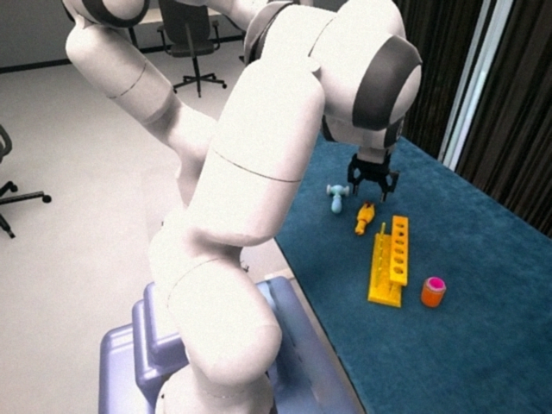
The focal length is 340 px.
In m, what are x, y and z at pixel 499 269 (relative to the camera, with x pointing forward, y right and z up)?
(0.889, 0.580, -0.162)

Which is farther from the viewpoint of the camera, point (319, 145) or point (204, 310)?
point (319, 145)

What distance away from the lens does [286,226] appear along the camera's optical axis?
1055mm

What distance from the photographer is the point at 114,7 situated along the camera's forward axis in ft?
1.717

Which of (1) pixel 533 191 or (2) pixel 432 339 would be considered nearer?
(2) pixel 432 339

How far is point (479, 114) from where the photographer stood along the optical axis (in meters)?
1.148

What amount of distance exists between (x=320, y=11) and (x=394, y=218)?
0.655 meters

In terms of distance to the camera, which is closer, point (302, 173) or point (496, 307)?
point (302, 173)

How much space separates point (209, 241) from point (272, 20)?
0.267 meters

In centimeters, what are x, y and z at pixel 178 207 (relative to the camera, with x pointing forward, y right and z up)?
(97.7, -27.6, -0.1)

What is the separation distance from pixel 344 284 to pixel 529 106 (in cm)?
77.8

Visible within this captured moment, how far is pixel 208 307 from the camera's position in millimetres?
379

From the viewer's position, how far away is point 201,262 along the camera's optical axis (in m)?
0.426

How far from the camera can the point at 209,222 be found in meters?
0.367

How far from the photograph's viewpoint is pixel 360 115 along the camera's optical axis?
373 millimetres

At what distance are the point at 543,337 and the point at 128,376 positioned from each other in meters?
1.122

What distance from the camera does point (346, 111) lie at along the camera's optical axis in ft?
1.258
